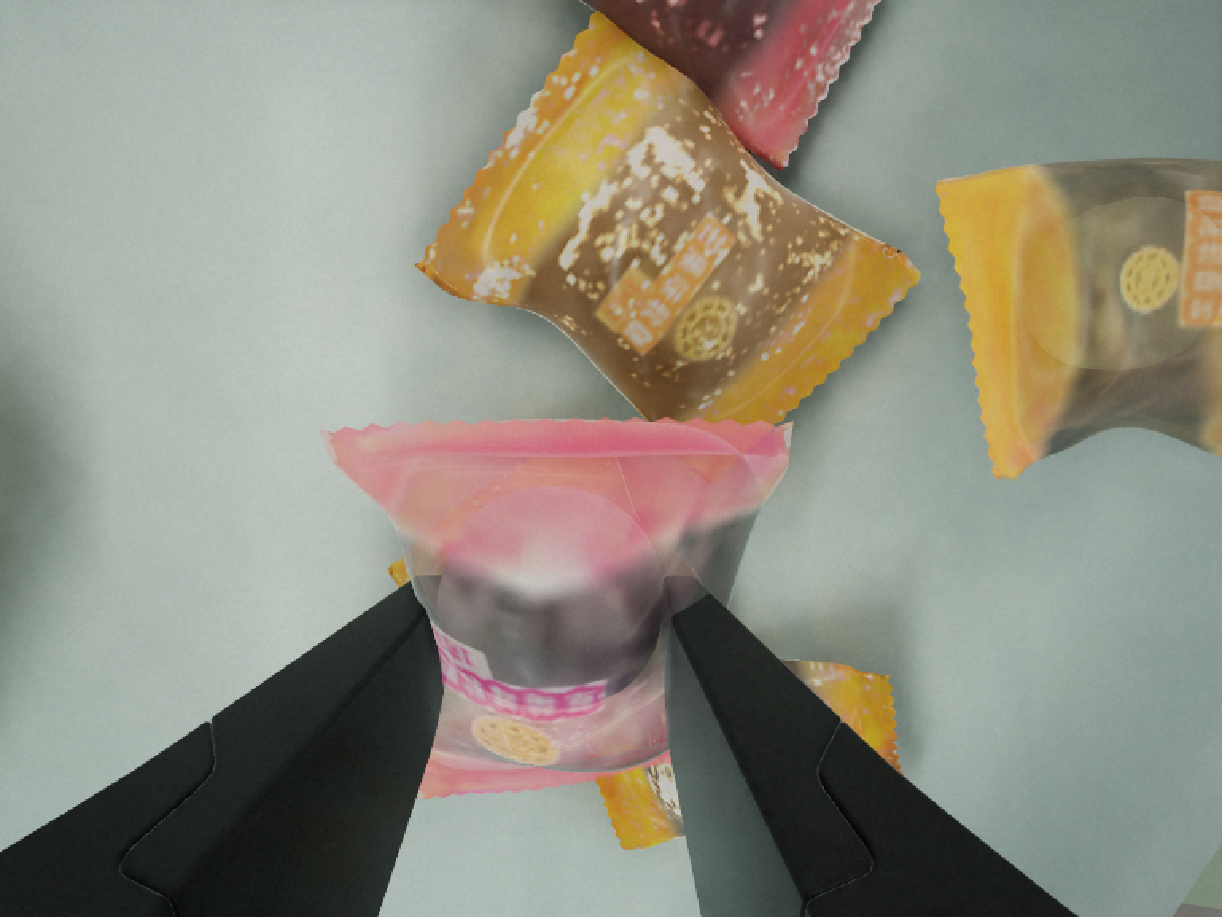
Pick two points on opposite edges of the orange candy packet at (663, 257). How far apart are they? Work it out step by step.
True size ≈ 6.9 cm
Opposite edges: (503, 137), (825, 379)
Apparent size = sqrt((825 - 503)^2 + (379 - 137)^2) = 403 px
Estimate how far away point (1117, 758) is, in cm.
16.9
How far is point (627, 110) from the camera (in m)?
0.104
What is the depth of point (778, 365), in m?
0.120
